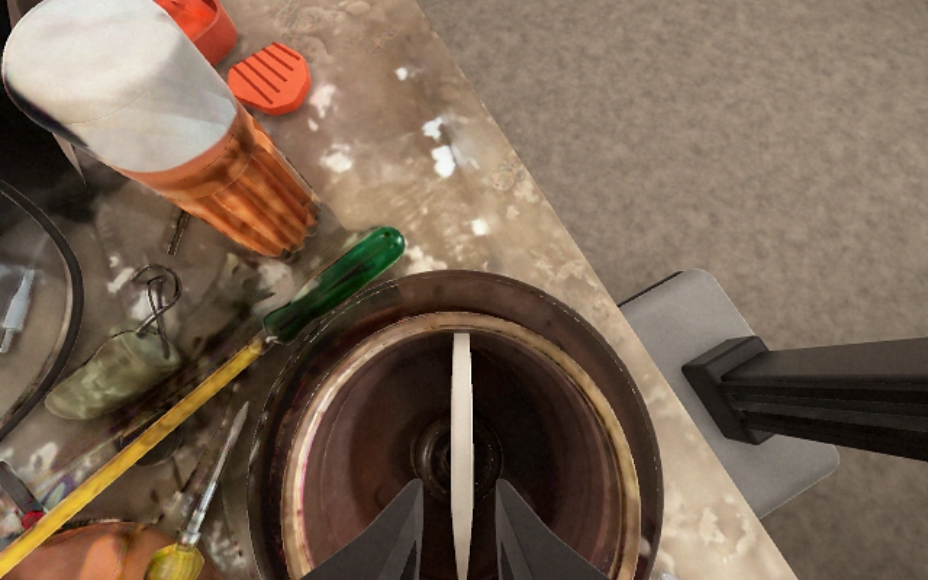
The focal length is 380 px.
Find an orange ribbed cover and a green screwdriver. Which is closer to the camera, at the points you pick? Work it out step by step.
Orange ribbed cover: at (260, 83), depth ≈ 25.9 cm
Green screwdriver: at (360, 260), depth ≈ 21.6 cm
Comparison: 21.6 < 25.9
Answer: green screwdriver
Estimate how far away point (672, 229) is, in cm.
105.7
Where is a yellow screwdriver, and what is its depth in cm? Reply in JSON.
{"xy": [173, 558], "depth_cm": 17.7}
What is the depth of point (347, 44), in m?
0.277
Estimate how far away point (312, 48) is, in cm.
27.7
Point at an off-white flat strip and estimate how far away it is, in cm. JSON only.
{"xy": [457, 495], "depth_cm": 17.9}
